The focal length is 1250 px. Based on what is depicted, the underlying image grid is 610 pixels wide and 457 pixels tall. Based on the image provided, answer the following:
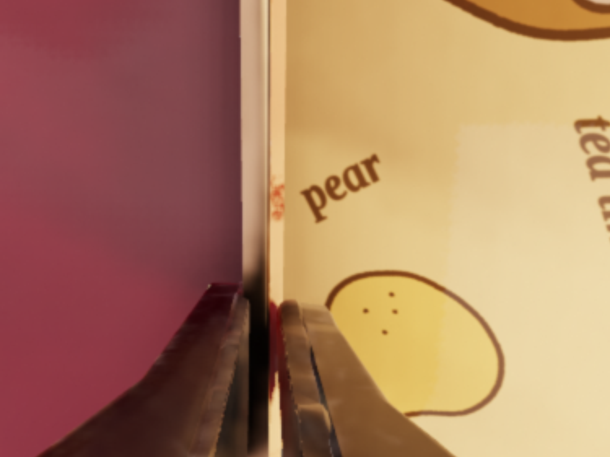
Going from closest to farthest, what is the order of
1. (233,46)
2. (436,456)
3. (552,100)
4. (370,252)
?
1. (436,456)
2. (233,46)
3. (552,100)
4. (370,252)

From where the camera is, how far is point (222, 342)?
12.1 cm

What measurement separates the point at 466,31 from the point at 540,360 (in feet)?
0.17

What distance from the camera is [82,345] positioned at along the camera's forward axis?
177mm

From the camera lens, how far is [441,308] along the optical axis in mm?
189

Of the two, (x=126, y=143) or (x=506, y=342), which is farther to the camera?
(x=506, y=342)

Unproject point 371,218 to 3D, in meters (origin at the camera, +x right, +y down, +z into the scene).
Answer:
(0.010, -0.001, 0.185)

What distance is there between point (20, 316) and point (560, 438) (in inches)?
3.32

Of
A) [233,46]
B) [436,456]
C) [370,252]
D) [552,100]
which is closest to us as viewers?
[436,456]

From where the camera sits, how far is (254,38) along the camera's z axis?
0.12 metres

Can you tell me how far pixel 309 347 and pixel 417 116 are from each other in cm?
5.5

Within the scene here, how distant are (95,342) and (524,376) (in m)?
0.07

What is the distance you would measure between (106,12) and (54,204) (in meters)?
0.03

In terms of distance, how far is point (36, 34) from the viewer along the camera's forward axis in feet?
0.50

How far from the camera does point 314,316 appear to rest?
141mm

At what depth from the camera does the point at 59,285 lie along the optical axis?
172 mm

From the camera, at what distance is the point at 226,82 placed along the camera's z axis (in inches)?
5.71

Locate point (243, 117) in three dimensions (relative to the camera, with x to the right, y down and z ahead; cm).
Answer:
(-0.6, -1.1, 12.4)

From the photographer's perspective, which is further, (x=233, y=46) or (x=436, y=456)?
(x=233, y=46)

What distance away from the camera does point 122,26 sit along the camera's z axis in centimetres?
14.6

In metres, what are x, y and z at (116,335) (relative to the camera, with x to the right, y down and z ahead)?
(-0.026, 0.015, 0.173)

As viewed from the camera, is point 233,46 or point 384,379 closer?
point 233,46

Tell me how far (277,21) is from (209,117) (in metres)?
0.03
